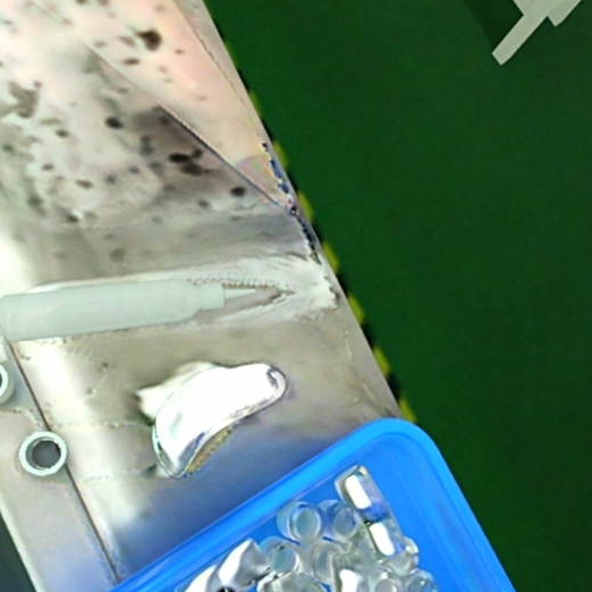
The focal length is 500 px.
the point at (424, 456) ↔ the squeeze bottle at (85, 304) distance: 9.9 inches.
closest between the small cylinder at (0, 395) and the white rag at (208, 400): The small cylinder.
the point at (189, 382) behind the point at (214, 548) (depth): 2.0 inches.
